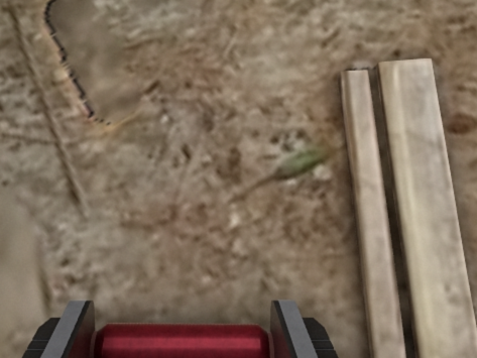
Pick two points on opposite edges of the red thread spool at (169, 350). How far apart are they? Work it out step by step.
Actual span ≈ 5.5 cm
Endpoints: (89, 350), (274, 350)
Span in pixels = 274 - 89 = 185 px
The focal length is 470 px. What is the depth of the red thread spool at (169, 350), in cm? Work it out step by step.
Depth = focal length × actual span / span in pixels = 470 × 5.5 / 185 = 14.0 cm
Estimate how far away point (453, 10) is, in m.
0.19
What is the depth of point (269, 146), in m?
0.18
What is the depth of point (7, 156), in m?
0.18
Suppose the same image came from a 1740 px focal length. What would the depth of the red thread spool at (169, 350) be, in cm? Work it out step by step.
Depth = focal length × actual span / span in pixels = 1740 × 5.5 / 185 = 51.7 cm
